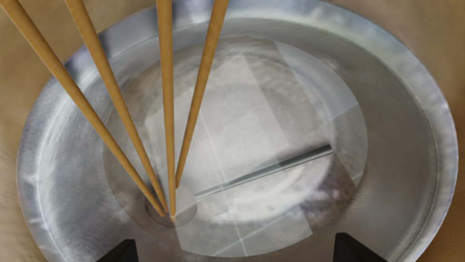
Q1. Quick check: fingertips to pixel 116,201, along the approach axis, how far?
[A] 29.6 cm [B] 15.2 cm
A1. B

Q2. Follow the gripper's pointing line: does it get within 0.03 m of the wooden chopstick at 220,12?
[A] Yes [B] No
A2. B

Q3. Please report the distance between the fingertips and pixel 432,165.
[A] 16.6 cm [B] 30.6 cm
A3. A

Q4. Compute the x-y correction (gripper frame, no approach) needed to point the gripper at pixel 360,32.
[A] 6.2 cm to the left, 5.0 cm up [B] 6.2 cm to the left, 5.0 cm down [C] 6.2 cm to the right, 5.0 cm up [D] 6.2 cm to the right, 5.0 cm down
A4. C

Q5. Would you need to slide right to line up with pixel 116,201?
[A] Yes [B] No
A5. B

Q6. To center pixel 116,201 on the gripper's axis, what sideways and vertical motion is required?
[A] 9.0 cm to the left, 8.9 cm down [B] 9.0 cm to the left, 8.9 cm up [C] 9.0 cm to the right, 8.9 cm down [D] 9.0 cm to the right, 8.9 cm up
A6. A

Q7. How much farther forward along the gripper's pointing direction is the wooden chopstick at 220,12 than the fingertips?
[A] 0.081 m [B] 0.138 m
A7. A

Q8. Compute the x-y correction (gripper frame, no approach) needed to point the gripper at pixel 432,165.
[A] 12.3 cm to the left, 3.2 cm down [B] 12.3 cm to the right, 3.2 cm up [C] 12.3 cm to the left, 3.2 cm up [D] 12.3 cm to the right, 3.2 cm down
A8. D

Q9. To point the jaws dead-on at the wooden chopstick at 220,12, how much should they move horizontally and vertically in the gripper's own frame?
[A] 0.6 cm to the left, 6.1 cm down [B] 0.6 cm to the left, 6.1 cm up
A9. B

